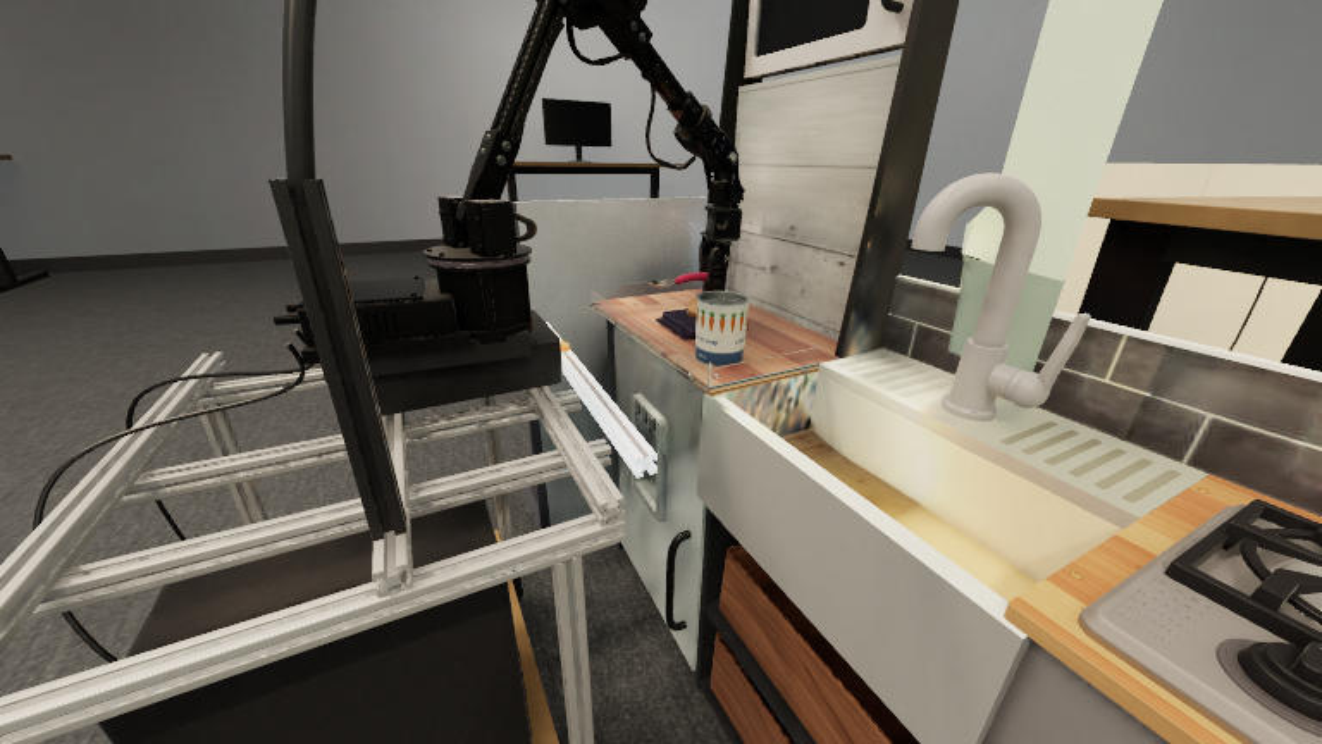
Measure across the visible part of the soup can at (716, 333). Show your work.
Real size ≈ 6.0 cm
Edge pixels: (695, 332), (745, 335)
Apparent size = √((745 − 695)² + (335 − 332)²) = 50 px
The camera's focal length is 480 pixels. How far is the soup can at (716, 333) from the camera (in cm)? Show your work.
Depth = focal length × real size / apparent size = 480 × 6.0 / 50 = 57.6 cm
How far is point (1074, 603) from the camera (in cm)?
27.6
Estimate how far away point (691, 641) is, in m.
0.734
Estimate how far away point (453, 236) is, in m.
0.469
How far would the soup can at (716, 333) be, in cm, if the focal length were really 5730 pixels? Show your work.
Depth = focal length × real size / apparent size = 5730 × 6.0 / 50 = 687.6 cm
